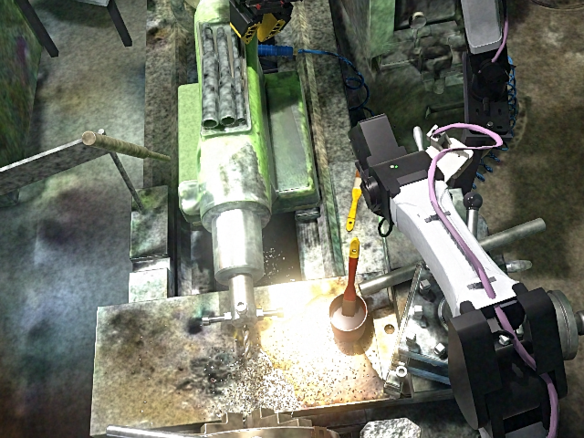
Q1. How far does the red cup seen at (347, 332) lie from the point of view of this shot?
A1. 0.929 metres

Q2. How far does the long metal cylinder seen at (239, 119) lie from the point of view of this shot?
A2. 0.961 metres

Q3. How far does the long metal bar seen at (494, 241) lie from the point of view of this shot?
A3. 0.940 metres

